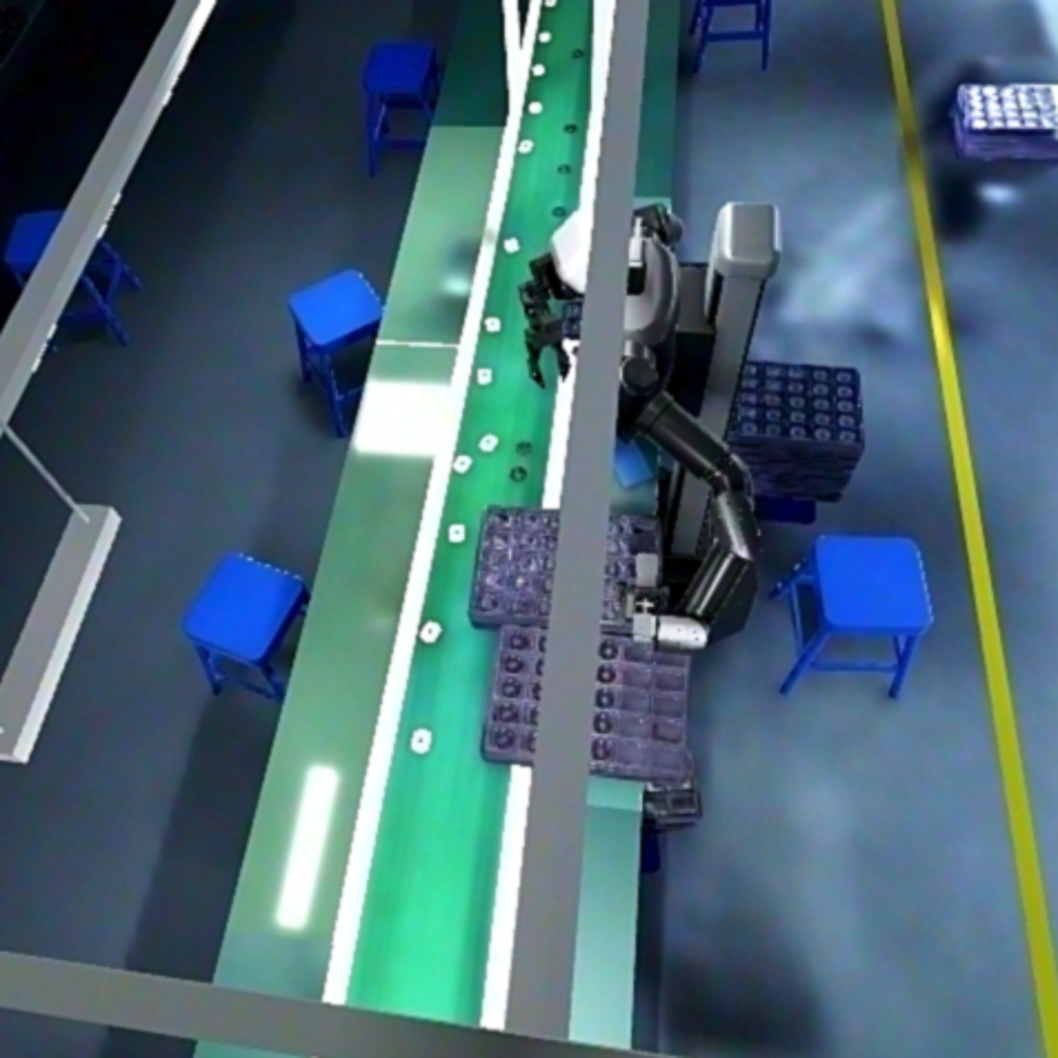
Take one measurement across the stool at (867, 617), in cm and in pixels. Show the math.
Actual span ≈ 40.4 cm
Endpoints: (791, 614), (930, 620)
Span in pixels = √((930 - 791)² + (620 - 614)²) = 139 px
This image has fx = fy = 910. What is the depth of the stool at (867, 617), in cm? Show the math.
Distance from the camera = focal length · actual span / span in pixels = 910 · 40.4 / 139 = 264.5 cm
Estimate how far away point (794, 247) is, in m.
3.696
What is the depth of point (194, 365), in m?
3.653
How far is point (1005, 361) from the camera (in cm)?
331.6
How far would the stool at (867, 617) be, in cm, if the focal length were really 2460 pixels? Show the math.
Distance from the camera = focal length · actual span / span in pixels = 2460 · 40.4 / 139 = 715.0 cm
